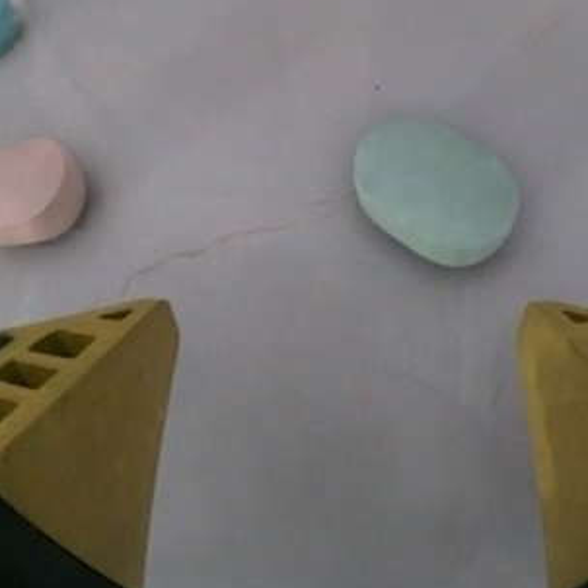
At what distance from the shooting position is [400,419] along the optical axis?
145mm

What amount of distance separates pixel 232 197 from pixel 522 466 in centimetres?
14.4

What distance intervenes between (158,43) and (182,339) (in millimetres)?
160

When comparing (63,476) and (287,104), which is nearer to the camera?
(63,476)

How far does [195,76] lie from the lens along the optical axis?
0.203m

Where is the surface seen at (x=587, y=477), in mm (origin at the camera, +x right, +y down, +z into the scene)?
(46, 33, 63)

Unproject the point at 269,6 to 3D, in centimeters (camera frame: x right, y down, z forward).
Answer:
(-1.6, -15.4, 21.6)

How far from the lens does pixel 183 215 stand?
0.584 feet

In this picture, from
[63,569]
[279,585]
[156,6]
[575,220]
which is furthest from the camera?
[156,6]

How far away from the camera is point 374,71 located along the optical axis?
193 mm

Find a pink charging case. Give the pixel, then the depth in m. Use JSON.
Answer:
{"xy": [26, 180], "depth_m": 0.158}

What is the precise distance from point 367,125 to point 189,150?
7.7 cm

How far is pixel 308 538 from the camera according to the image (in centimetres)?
13.6

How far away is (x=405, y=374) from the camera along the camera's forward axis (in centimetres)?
15.0

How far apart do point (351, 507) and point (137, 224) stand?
130 millimetres

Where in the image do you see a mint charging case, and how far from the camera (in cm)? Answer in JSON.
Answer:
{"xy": [400, 176], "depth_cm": 14.2}

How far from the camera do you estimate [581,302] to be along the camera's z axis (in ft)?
0.487

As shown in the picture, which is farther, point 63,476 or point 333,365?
point 333,365

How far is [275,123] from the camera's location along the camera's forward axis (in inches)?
7.41
